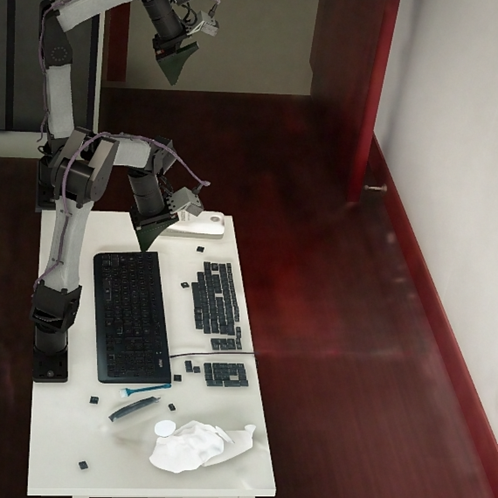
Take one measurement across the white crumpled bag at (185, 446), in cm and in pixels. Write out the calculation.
Actual span ≈ 12.9 cm
Opposite edges: (156, 441), (221, 453)
Span in pixels = √((221 - 156)² + (453 - 441)²) = 66 px
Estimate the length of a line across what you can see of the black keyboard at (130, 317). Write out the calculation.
Actual span ≈ 14.7 cm
Opposite edges: (95, 319), (164, 316)
Span in pixels = √((164 - 95)² + (319 - 316)²) = 69 px
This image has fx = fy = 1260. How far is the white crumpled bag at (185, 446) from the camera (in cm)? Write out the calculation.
Depth = focal length × actual span / span in pixels = 1260 × 12.9 / 66 = 246.3 cm
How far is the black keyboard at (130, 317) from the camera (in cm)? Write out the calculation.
Depth = focal length × actual span / span in pixels = 1260 × 14.7 / 69 = 268.4 cm
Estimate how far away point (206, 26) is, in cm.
287.2
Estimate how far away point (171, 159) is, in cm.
272.0
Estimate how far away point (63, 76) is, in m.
2.874
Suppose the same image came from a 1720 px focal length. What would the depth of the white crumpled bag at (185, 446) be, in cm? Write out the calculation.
Depth = focal length × actual span / span in pixels = 1720 × 12.9 / 66 = 336.2 cm
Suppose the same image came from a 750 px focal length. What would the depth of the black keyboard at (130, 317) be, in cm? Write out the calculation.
Depth = focal length × actual span / span in pixels = 750 × 14.7 / 69 = 159.8 cm
